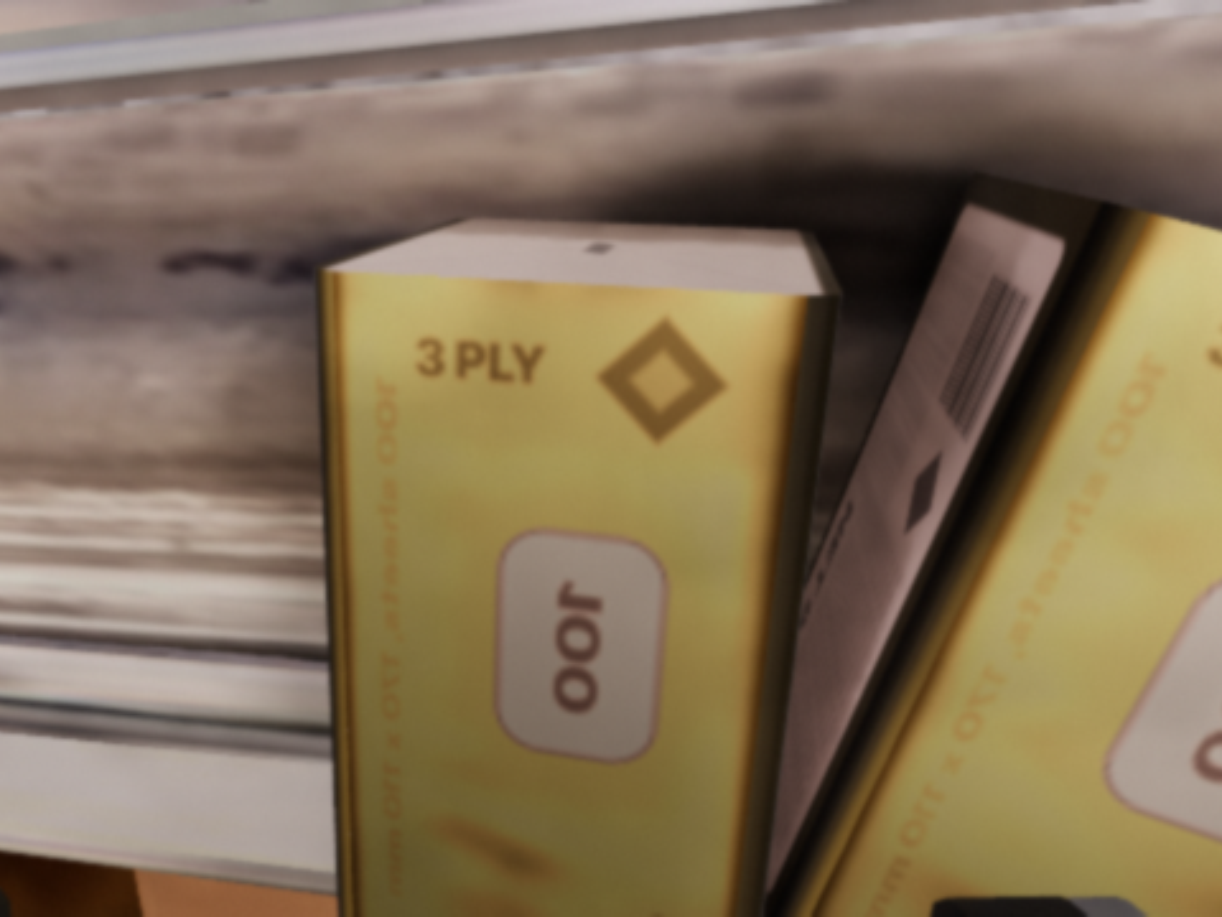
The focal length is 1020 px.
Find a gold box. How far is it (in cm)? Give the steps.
Pixel: (653, 454)
Edge pixels: (326, 568), (807, 568)
Size in pixels = 807 - 326 = 481 px
Physical size: about 6.8 cm
Depth = focal length * physical size / size in pixels = 1020 * 6.8 / 481 = 14.4 cm
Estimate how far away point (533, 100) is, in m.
0.202
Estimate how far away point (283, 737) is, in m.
0.269
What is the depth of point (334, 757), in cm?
16.4
